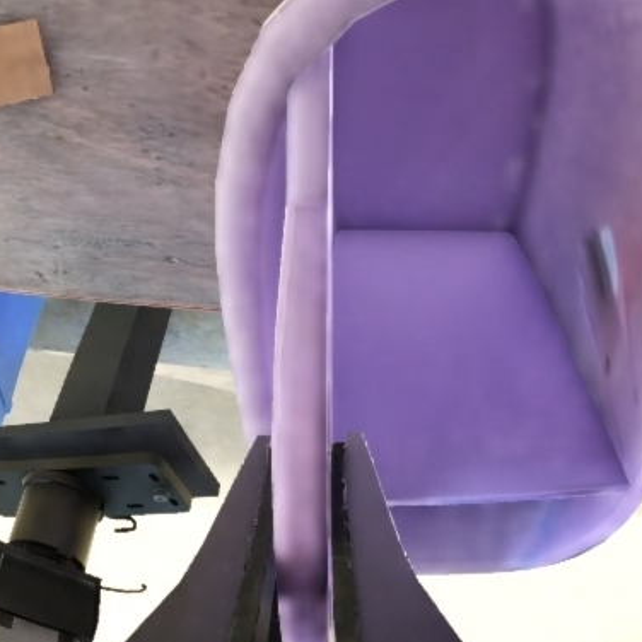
How far is the spot at pixel (516,238) from me, looking through this camera? 28.2 centimeters.
Can you tell how far the flat brown strip at pixel (12,48) is from the camera? 23.9 centimeters.
What's the camera's distance to the spot at pixel (559,379)? 22.1 centimeters.
How far does the spot at pixel (28,437) lie from the point of view of this shot? 44.3 centimeters.
Depth to the spot at pixel (559,526), please. 21.5 centimeters.
checking depth order, the spot at pixel (195,132) or the spot at pixel (291,453) nearer the camera? The spot at pixel (291,453).
